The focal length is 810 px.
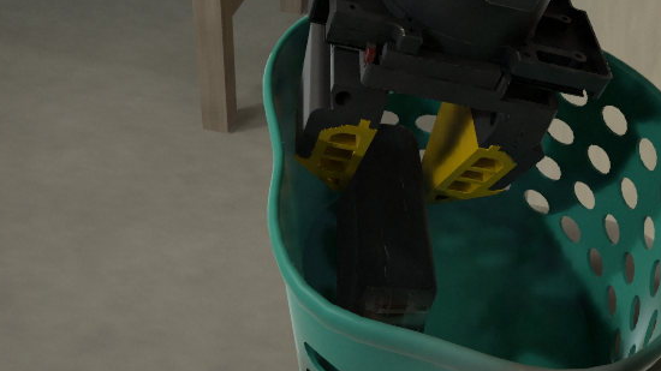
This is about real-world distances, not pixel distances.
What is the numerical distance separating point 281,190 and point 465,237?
0.510 ft

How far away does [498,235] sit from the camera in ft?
1.302

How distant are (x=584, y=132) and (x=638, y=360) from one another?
154 mm

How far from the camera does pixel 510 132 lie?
286mm

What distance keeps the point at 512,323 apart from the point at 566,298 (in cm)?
3.1

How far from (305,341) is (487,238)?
6.49 inches

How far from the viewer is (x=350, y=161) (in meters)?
0.316

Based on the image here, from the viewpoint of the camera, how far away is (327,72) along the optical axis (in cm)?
29.7

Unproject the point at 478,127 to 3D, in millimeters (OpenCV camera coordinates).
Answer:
(55, -21, 300)

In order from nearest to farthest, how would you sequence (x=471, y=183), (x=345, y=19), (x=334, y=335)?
(x=334, y=335)
(x=345, y=19)
(x=471, y=183)

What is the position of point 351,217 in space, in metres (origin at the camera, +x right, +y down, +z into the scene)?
(0.009, 0.014, 0.349)

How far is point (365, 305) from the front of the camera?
0.290 m

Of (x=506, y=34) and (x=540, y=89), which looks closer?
(x=506, y=34)

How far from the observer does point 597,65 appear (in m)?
0.283

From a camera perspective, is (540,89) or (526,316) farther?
(526,316)

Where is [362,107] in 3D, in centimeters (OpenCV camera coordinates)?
(1.1, -2.7, 28.3)

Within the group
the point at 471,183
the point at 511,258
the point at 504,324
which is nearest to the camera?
the point at 471,183

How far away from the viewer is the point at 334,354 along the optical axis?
243mm

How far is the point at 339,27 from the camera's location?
26.2cm

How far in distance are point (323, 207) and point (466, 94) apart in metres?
0.149

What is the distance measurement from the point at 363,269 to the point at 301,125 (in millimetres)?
60

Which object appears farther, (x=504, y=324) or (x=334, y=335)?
(x=504, y=324)

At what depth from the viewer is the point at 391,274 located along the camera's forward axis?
29.0 centimetres
